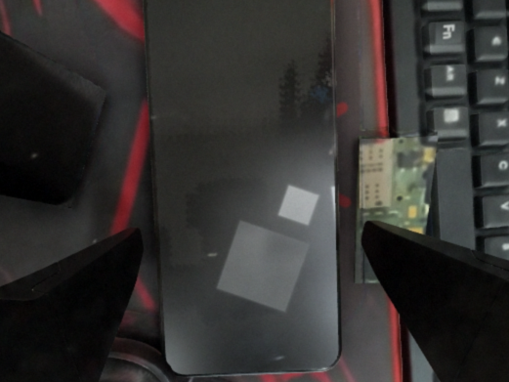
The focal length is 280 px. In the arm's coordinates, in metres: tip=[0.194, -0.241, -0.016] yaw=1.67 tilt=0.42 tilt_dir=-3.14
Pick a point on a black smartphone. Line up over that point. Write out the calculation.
Black smartphone: at (257, 234)
Spot straight below the gripper: (250, 236)
Error right in the picture ≈ 0.003 m
Error up in the picture ≈ 0.000 m
Picture right, in the arm's axes = (cos(yaw), sin(yaw)) = (cos(1.67), sin(1.67)) = (-0.099, 0.995)
Picture up, in the arm's axes = (-sin(yaw), cos(yaw)) = (-0.995, -0.099)
Move = error right · picture right + error up · picture up = 0.003 · (-0.099, 0.995) + 0.000 · (-0.995, -0.099) = (0.000, 0.003) m
Goal = tip + move = (0.194, -0.241) + (0.000, 0.003) = (0.194, -0.238) m
Distance to move = √(0.000² + 0.003²) = 0.003 m
Already lined up (within 0.02 m)? 0.003 < 0.02, so yes
